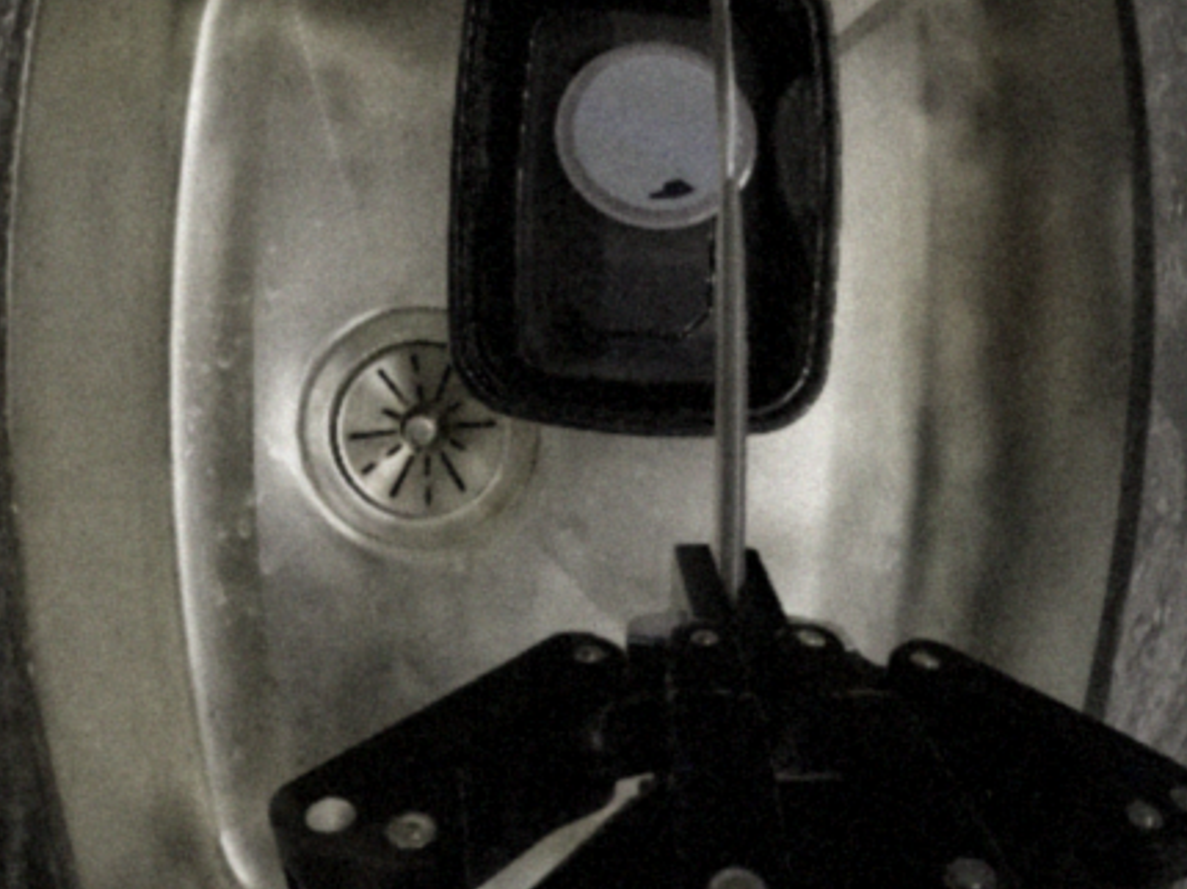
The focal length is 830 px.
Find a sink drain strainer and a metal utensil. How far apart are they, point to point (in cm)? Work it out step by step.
Sink drain strainer: pixel (423, 429), depth ≈ 38.8 cm
Metal utensil: pixel (730, 407), depth ≈ 15.4 cm
Difference across the image ≈ 9.5 cm
Depth difference = 38.8 − 15.4 = 23.4 cm
Straight-line distance = √(difference across the image² + depth difference²) = √(9.5² + 23.4²) = 25.3 cm
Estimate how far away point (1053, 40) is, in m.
0.244
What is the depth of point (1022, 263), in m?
0.299
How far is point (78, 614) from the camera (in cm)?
30.6
